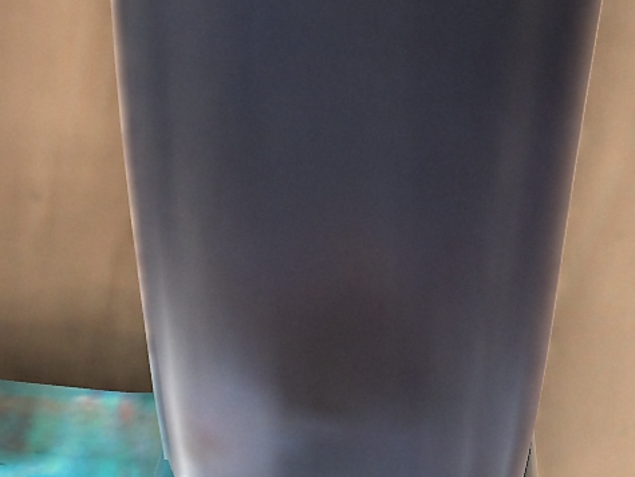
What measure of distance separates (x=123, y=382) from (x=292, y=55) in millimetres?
83

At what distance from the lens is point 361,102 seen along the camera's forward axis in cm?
8.1

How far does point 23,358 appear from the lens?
153mm

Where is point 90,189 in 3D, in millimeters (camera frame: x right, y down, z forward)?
(-26, -6, 137)

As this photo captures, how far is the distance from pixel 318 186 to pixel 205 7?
0.051ft

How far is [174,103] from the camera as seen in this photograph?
0.278ft

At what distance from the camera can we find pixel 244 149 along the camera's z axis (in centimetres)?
8.5

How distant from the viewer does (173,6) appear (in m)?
0.080

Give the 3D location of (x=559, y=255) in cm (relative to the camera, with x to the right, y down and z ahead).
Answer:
(1.9, 0.1, 9.5)

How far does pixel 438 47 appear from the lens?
0.256 ft

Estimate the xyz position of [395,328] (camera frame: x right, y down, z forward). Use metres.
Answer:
(0.006, 0.007, 0.093)

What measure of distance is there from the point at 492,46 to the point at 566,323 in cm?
7.1

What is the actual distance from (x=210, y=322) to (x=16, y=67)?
48 millimetres

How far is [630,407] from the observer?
5.89 inches

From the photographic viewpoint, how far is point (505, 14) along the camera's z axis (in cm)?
7.6

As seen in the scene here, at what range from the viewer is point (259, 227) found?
0.089 meters
